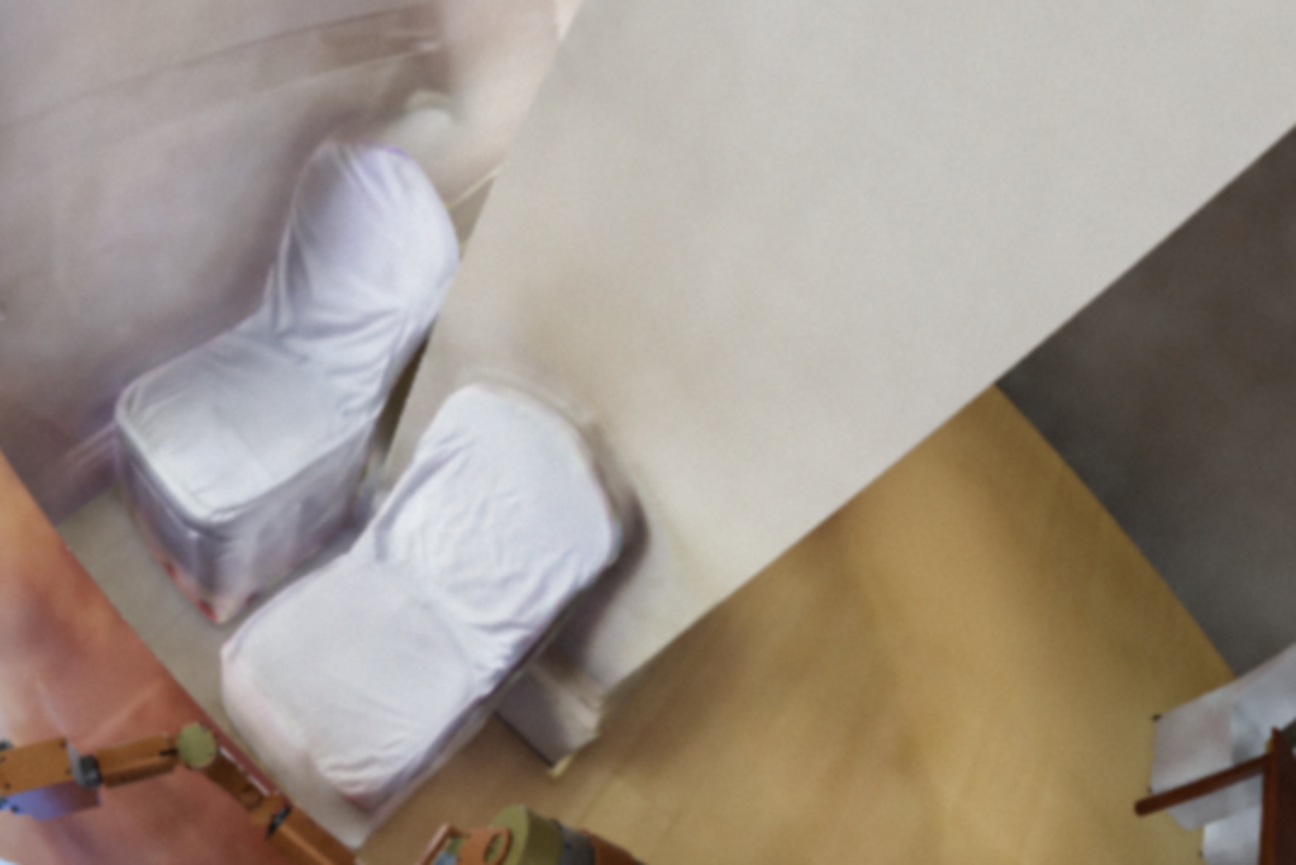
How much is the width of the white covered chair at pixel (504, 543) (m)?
0.43 metres
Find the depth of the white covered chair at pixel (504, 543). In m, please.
1.35 metres
